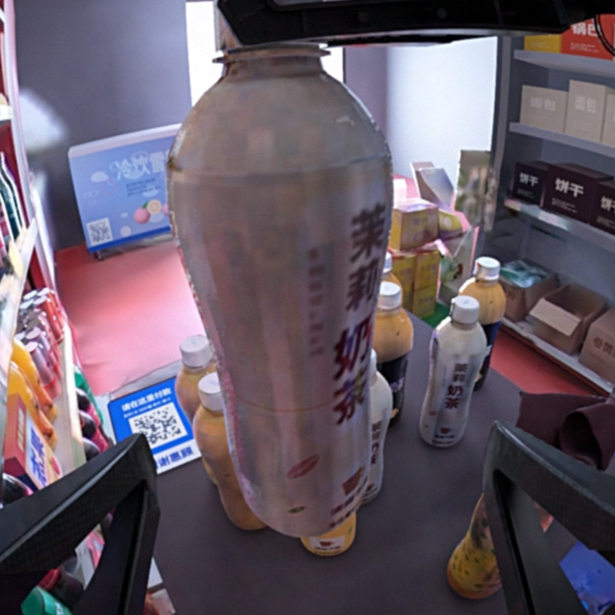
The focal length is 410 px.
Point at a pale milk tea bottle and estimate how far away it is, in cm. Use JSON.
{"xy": [286, 147], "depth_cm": 8.5}
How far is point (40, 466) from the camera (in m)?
0.622
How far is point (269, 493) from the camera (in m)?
0.156
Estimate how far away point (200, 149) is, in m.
0.090
